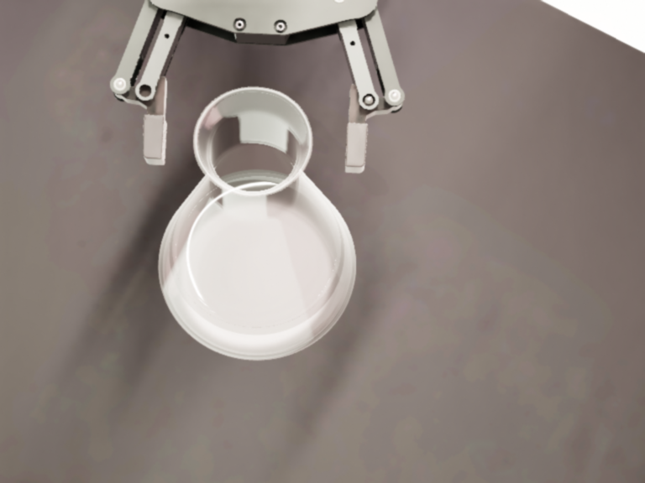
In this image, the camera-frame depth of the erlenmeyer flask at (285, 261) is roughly 38.1in.
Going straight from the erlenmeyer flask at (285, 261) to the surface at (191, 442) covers 4.0in.
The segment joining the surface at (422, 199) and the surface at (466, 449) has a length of 4.6in.
